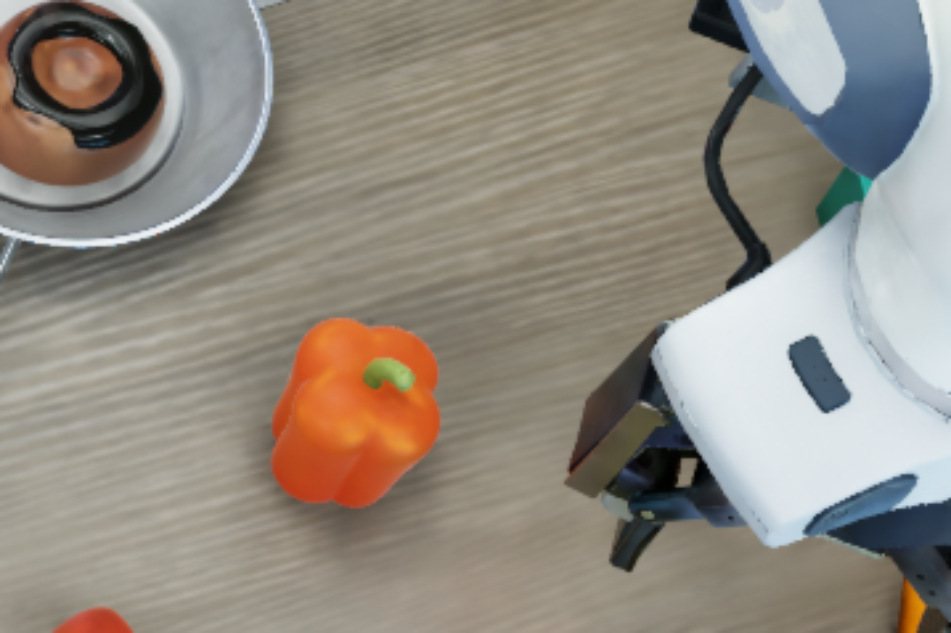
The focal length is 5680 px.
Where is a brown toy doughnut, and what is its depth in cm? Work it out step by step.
Position in the image: (64, 120)
Edges: (0, 28), (135, 162)
Size in the image = sqrt((135 - 0)^2 + (162 - 28)^2) = 190 px
Physical size: about 6.0 cm
Depth = focal length * physical size / size in the image = 5680 * 6.0 / 190 = 179.4 cm
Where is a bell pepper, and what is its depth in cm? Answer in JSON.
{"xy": [350, 377], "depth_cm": 170.9}
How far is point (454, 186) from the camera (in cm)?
181.5
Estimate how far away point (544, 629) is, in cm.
174.2
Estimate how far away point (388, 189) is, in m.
1.810
